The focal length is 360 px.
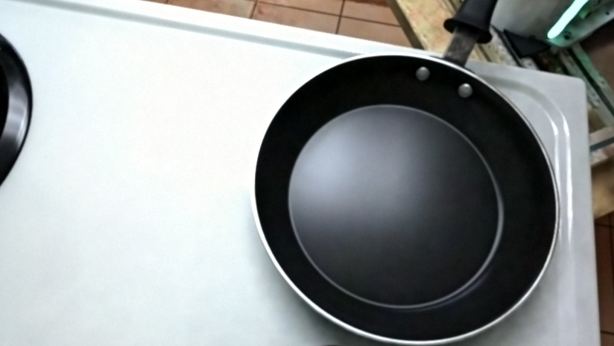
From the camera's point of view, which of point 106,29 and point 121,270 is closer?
point 121,270

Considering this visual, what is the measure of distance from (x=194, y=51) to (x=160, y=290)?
20.7 cm

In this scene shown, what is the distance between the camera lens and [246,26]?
34.4 centimetres

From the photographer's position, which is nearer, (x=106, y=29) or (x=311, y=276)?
(x=311, y=276)

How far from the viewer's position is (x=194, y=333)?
245mm

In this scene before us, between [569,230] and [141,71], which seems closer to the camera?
[569,230]

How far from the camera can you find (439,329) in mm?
212

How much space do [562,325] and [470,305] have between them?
0.076 m

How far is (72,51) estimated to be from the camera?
1.124 ft

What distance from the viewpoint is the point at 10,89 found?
0.321 m

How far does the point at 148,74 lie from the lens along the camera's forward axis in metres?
0.332

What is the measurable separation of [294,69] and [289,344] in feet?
0.742

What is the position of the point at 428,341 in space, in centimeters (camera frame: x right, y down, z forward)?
(7.0, 9.7, 19.8)

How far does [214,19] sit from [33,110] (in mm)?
168

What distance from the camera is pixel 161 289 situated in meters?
0.258

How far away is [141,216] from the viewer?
0.280m

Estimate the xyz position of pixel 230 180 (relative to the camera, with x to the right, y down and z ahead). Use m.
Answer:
(-0.058, 0.007, 0.290)
